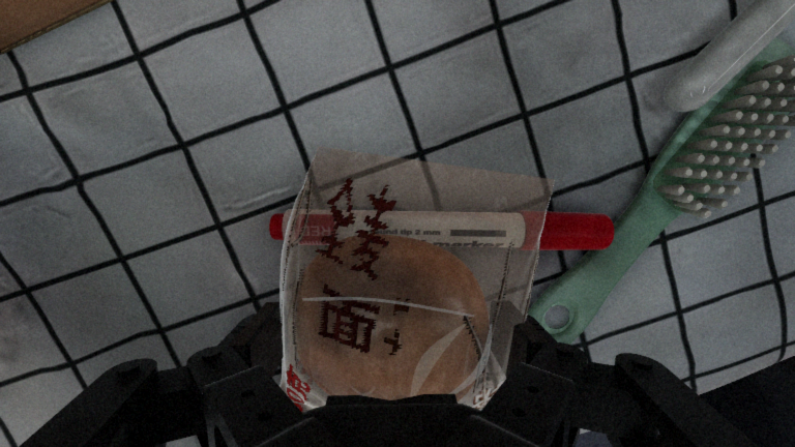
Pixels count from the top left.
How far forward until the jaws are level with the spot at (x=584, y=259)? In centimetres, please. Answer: 0.8 cm
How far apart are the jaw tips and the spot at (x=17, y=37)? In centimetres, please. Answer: 18.4 cm
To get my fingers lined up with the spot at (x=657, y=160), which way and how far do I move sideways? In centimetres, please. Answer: Right 11.8 cm
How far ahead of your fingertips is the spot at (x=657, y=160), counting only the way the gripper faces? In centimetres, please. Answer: 0.8 cm
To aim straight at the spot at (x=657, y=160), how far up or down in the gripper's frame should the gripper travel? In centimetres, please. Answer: Up 6.7 cm
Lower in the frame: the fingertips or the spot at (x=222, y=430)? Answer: The spot at (x=222, y=430)
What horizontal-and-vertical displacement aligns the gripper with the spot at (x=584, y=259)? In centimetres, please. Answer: Right 9.0 cm, then up 2.3 cm
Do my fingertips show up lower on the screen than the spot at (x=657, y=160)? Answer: Yes
